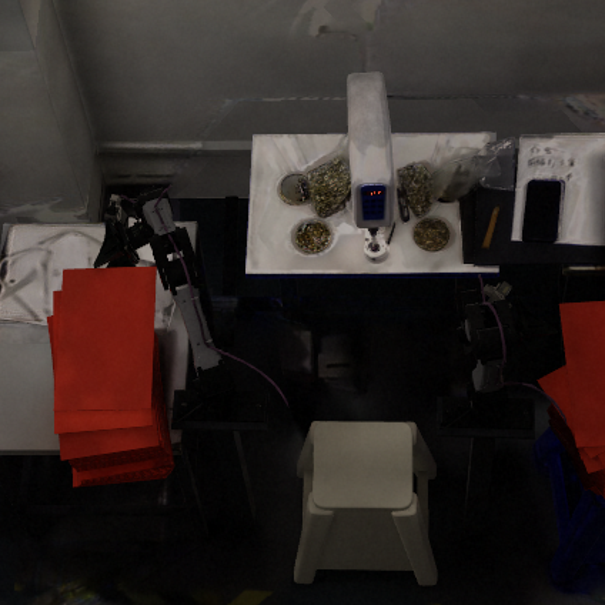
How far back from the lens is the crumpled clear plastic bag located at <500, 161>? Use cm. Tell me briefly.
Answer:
Maybe 440 cm.
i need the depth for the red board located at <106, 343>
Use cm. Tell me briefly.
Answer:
415 cm or so.
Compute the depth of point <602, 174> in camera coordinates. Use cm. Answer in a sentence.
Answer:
It's about 438 cm away.
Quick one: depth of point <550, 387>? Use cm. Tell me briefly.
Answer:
415 cm, roughly.
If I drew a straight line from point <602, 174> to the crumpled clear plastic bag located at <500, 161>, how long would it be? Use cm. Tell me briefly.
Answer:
Around 25 cm, point to point.
